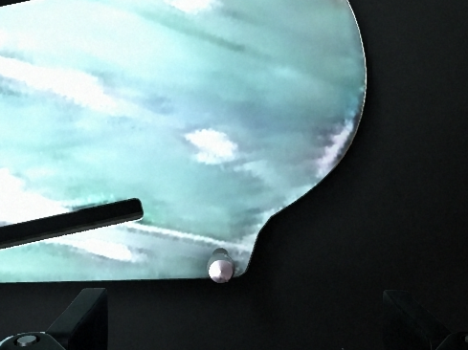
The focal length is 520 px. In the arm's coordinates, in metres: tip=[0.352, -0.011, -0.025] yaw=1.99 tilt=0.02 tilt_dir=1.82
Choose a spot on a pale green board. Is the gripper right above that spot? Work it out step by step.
Pale green board: at (237, 128)
Where the gripper would land: (236, 250)
Error right in the image ≈ 0.000 m
Error up in the image ≈ 0.057 m
Image right, in the arm's axes = (cos(yaw), sin(yaw)) = (cos(1.99), sin(1.99)) = (-0.407, 0.913)
Image up, in the arm's axes = (-sin(yaw), cos(yaw)) = (-0.913, -0.407)
Move = error right * image right + error up * image up = 0.000 * (-0.407, 0.913) + 0.057 * (-0.913, -0.407) = (-0.052, -0.023) m
Target = tip + move = (0.352, -0.011) + (-0.052, -0.023) = (0.300, -0.034) m
Length of the move = sqrt((-0.052)^2 + (-0.023)^2) = 0.057 m
Lined up (within 0.02 m)? 0.057 >= 0.02, so no
